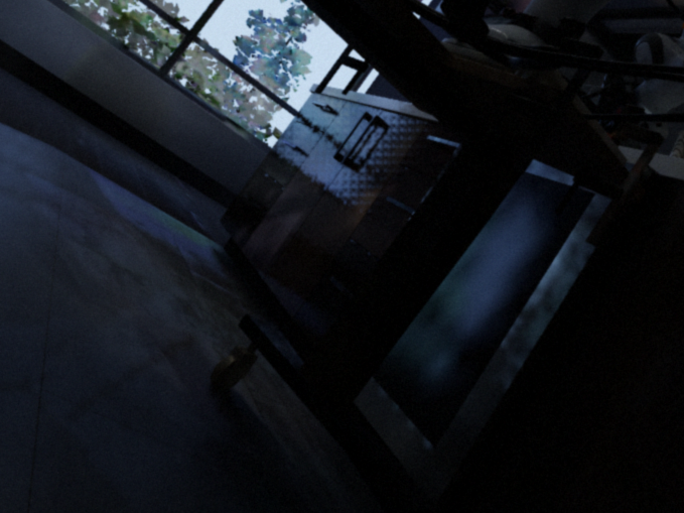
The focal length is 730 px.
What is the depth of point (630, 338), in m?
1.23
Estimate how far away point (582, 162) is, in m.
1.18
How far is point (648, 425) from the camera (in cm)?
110.7
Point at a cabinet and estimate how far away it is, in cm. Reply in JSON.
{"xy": [318, 169], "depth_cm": 278.0}
